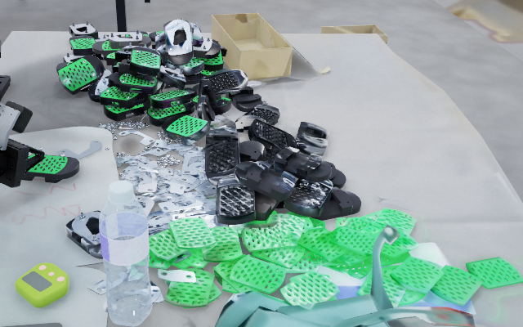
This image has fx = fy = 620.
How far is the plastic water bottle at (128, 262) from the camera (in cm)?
78.5
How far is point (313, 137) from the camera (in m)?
1.286
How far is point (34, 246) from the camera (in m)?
0.978
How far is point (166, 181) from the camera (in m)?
1.139
